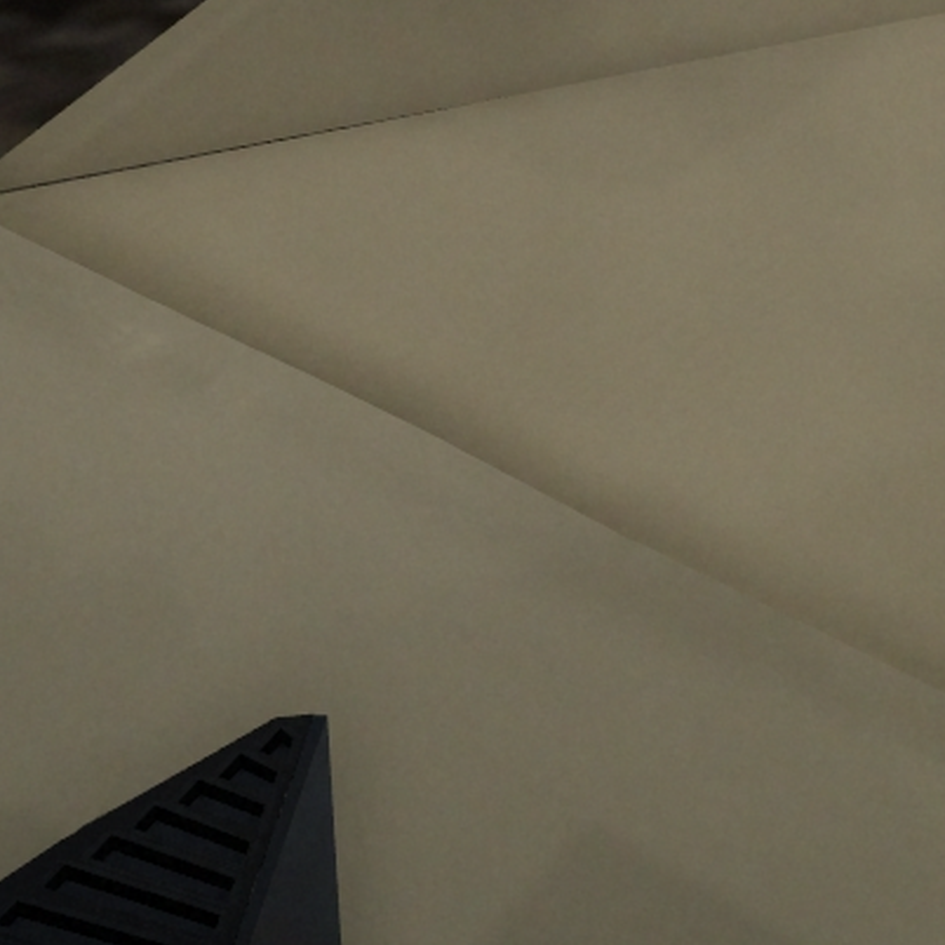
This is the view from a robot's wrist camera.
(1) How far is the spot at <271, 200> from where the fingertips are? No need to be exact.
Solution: 4 inches.
